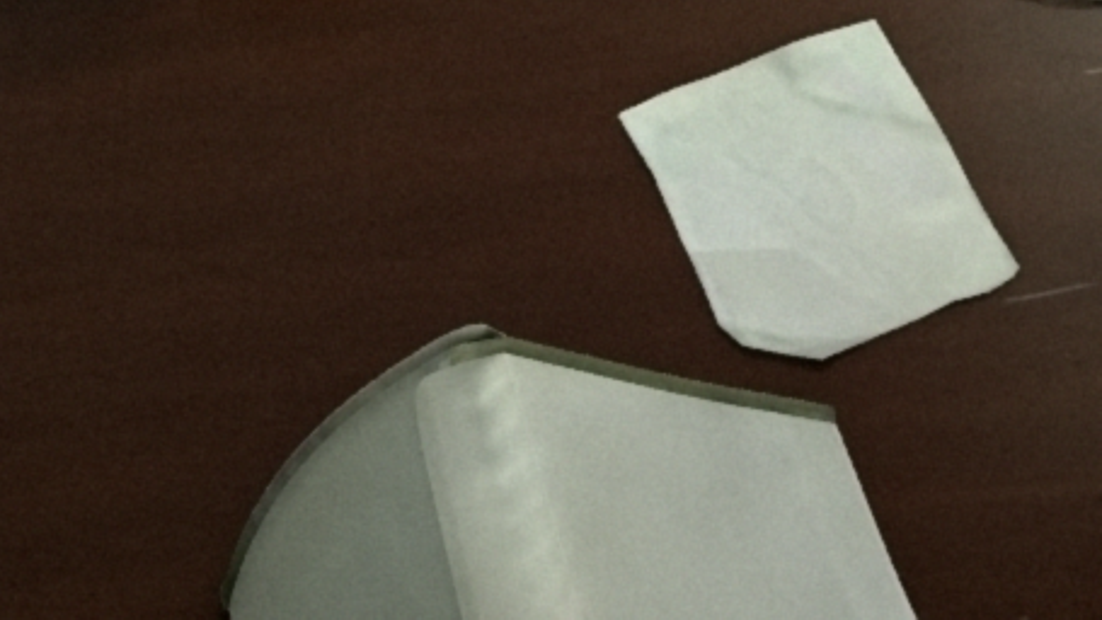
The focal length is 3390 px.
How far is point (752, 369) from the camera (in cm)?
164.9
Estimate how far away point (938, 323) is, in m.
1.65
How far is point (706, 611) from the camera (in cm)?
143.0
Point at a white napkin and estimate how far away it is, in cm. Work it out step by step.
Pixel: (848, 233)
Edges: (690, 257), (944, 135)
Size in the image = √((944 − 690)² + (257 − 135)²) = 282 px
True size ≈ 14.4 cm
Distance from the camera = focal length × true size ÷ size in the image = 3390 × 14.4 ÷ 282 = 173.1 cm
